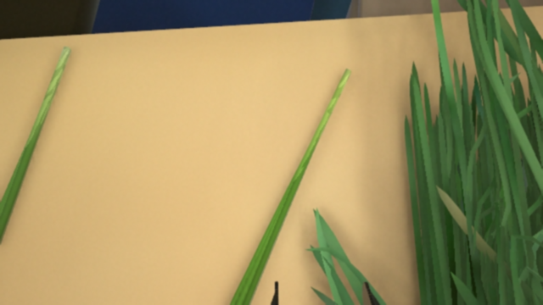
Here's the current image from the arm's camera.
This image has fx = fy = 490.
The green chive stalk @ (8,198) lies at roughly 0.238m from the camera.
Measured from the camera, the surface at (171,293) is 0.230m away.
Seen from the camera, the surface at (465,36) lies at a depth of 0.301m.
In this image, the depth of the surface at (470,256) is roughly 0.208m.
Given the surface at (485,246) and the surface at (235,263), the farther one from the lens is the surface at (235,263).
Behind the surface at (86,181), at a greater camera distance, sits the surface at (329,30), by 0.048m.
